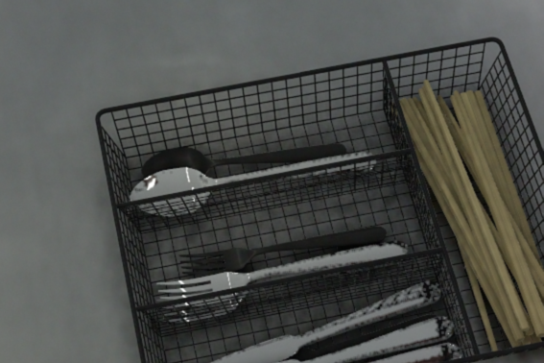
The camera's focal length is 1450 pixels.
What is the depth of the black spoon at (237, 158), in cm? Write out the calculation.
Physical size ≈ 14.4 cm
Endpoints: (145, 162), (329, 156)
Size in pixels = √((329 - 145)² + (162 - 156)²) = 184 px
Distance from the camera = focal length · physical size / size in pixels = 1450 · 14.4 / 184 = 113.5 cm
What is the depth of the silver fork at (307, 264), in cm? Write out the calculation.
Physical size ≈ 18.8 cm
Endpoints: (160, 291), (407, 247)
Size in pixels = √((407 - 160)² + (291 - 247)²) = 251 px
Distance from the camera = focal length · physical size / size in pixels = 1450 · 18.8 / 251 = 108.6 cm
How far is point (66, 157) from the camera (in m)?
1.147
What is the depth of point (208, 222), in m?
1.116
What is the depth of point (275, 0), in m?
1.222
